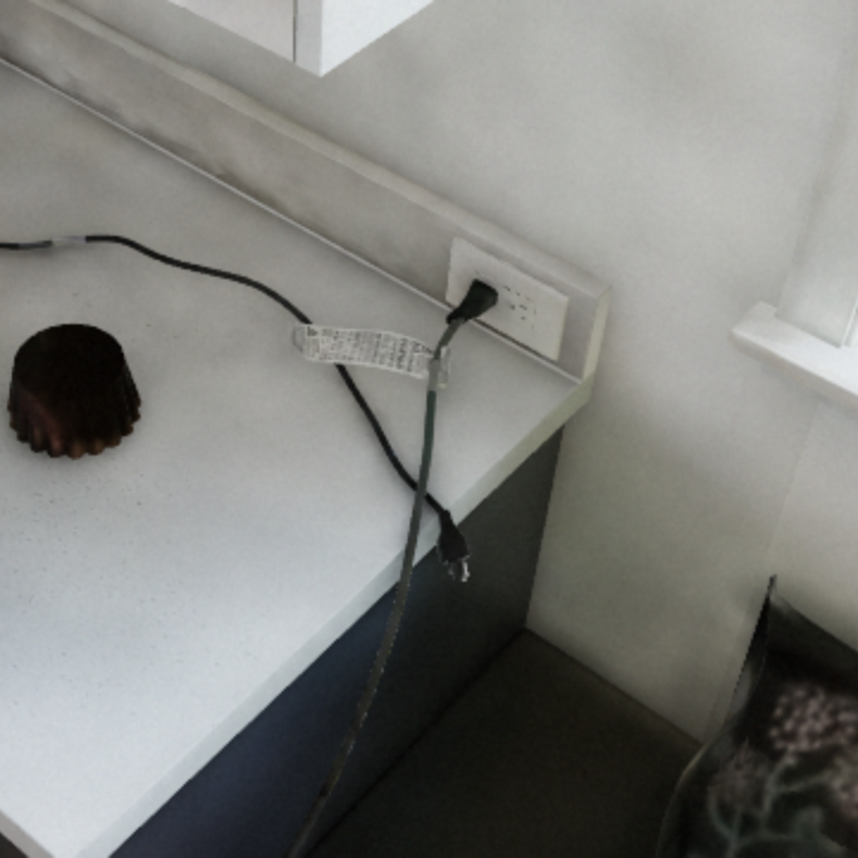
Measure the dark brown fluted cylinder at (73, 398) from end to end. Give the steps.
Actual size ≈ 12.1 cm
Opposite edges: (73, 324), (73, 459)
Apparent size = 459 - 324 = 135 px
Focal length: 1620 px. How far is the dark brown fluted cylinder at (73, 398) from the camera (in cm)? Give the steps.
Distance = focal length * actual size / apparent size = 1620 * 12.1 / 135 = 145.2 cm
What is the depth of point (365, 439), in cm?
140.3
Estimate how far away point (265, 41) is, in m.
0.93
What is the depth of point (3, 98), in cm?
175.4
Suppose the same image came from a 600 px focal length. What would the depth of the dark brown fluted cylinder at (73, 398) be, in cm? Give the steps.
Distance = focal length * actual size / apparent size = 600 * 12.1 / 135 = 53.8 cm
